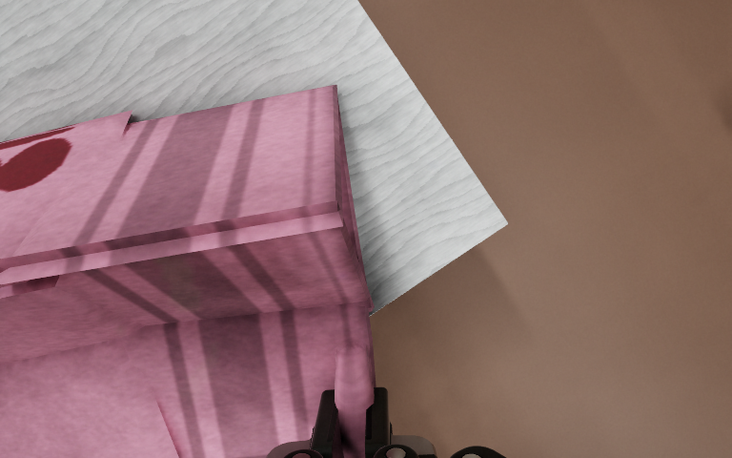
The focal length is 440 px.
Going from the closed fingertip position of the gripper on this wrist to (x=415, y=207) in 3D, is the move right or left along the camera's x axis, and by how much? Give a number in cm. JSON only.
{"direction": "right", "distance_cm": 2.0}

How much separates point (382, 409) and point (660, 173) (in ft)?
0.611

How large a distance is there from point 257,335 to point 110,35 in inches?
4.63

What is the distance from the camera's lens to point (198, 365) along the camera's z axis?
0.149 m

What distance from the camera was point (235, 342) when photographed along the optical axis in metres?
0.147

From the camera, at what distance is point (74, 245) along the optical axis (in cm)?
10.7

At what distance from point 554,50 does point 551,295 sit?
124mm

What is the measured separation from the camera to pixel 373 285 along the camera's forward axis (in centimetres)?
15.9

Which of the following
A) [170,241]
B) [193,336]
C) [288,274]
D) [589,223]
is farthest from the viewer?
[589,223]

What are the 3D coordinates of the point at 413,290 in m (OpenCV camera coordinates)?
(0.025, 0.032, 0.233)

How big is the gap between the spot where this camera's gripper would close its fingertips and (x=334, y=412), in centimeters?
2.3

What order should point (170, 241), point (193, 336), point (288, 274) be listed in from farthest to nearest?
point (193, 336)
point (288, 274)
point (170, 241)

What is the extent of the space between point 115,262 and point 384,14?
0.180m

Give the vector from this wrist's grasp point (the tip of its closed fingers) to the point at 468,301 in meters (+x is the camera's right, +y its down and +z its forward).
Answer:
(0.056, -0.028, 0.075)

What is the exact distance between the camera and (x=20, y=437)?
6.15 inches

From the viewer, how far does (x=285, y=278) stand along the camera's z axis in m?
0.125

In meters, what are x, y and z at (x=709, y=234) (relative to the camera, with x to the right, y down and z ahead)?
(0.173, 0.003, 0.223)

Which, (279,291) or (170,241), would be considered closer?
(170,241)

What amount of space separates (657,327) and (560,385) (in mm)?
57

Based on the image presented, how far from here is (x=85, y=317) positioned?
129mm

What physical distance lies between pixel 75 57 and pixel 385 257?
131 millimetres

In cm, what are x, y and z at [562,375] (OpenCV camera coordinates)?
(10.3, 7.7, 23.3)

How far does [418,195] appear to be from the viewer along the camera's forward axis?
156mm

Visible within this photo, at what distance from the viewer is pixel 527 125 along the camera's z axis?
224mm

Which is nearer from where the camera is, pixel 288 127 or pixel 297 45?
pixel 288 127

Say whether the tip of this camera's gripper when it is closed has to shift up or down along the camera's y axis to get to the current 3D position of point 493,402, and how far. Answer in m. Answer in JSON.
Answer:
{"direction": "down", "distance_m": 0.025}

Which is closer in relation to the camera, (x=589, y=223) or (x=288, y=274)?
(x=288, y=274)
